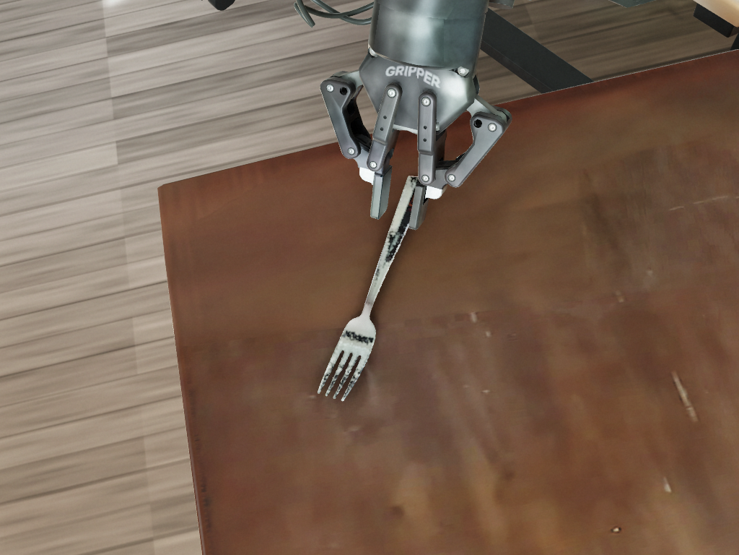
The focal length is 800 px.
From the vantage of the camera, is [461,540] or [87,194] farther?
[87,194]

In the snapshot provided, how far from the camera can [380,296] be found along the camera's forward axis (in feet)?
2.015

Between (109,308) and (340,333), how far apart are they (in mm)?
986

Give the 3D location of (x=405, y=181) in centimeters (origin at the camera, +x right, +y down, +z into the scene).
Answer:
(2.9, -7.9, 65.6)

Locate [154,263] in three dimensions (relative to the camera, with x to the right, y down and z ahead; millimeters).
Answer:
(-406, -27, 1509)

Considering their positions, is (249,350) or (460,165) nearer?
(460,165)

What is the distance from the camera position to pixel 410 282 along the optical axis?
61.7 centimetres

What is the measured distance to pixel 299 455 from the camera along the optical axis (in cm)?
56.8

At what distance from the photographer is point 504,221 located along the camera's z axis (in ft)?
2.074

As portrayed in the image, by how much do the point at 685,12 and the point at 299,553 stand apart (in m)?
1.511

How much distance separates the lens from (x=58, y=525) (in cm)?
131.7

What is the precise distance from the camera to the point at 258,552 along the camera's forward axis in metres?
0.543

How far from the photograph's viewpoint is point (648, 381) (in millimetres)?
569

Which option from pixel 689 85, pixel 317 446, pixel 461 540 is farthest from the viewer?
pixel 689 85

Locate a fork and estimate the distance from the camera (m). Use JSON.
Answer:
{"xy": [352, 342], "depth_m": 0.598}

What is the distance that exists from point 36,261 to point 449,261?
1.149 metres

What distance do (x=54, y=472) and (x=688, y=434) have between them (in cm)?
112.5

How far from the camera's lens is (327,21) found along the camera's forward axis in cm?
172.6
